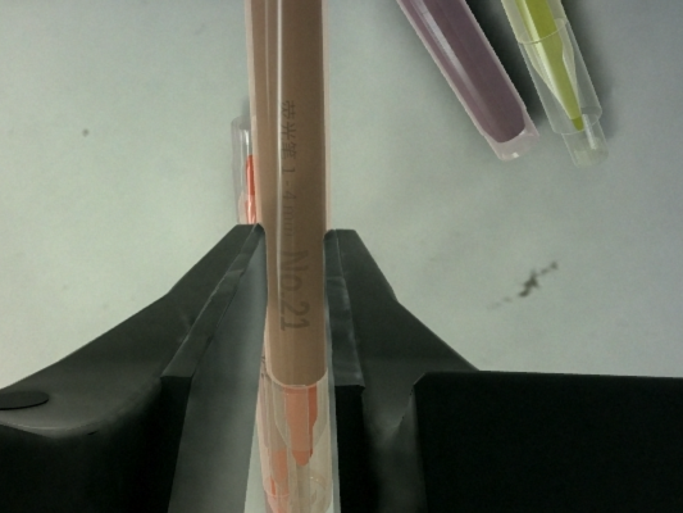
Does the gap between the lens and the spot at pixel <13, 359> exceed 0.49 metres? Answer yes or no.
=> No.
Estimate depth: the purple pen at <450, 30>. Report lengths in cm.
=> Maybe 18.6 centimetres.
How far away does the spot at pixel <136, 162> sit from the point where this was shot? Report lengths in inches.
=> 9.3 inches, roughly.
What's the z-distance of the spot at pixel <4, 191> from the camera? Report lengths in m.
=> Looks like 0.252 metres.
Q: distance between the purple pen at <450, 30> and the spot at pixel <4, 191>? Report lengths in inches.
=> About 5.3 inches, straight-line.
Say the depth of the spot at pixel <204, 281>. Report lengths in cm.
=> Looks like 11.4 centimetres.
